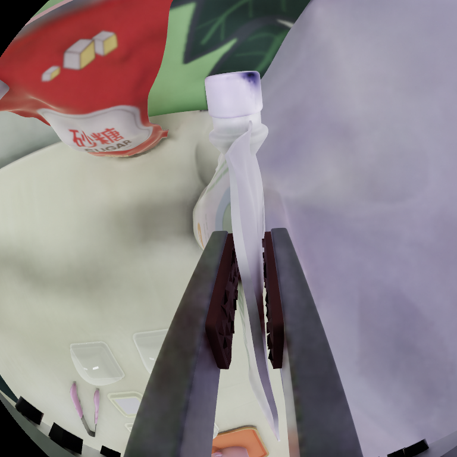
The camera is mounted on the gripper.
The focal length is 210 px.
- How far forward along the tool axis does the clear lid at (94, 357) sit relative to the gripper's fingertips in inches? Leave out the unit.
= 1.5
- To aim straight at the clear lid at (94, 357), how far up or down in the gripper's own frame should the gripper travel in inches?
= down by 7.5
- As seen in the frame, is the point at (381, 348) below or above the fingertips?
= below
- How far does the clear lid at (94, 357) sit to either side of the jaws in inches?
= left by 8.3
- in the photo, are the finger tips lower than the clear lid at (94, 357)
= no
